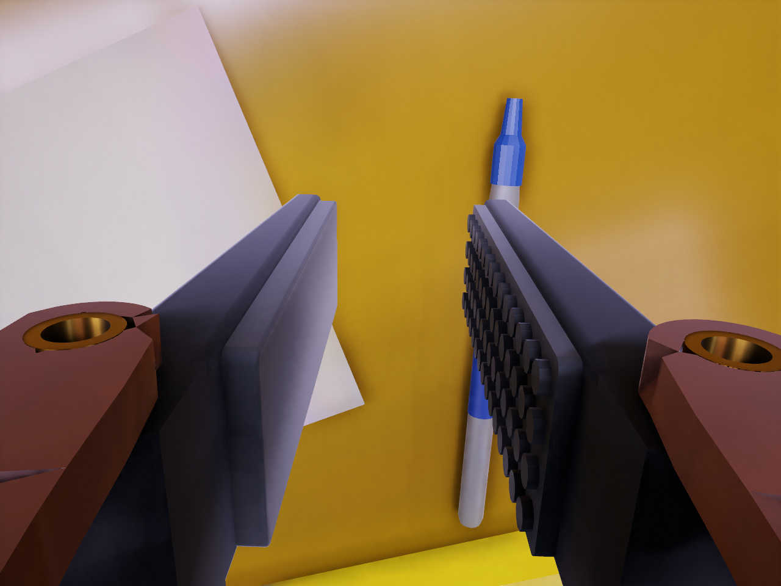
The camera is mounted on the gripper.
- pixel column 607, row 257 left/right of gripper: right
- pixel column 23, row 148 left/right from fingers: left: 11 cm
- fingertip plane to pixel column 470, row 88: 8 cm
- approach-axis distance from the gripper tips to pixel column 23, row 148: 8 cm
- pixel column 470, row 88 sideways correction: right: 2 cm
